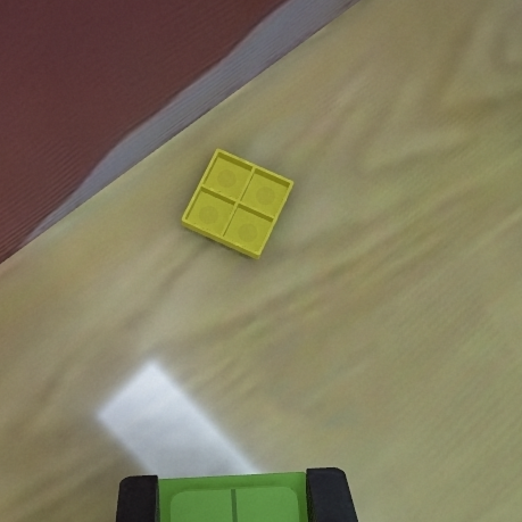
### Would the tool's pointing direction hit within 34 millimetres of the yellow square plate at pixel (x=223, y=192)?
yes

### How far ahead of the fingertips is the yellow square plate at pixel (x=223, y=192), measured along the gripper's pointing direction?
158 millimetres

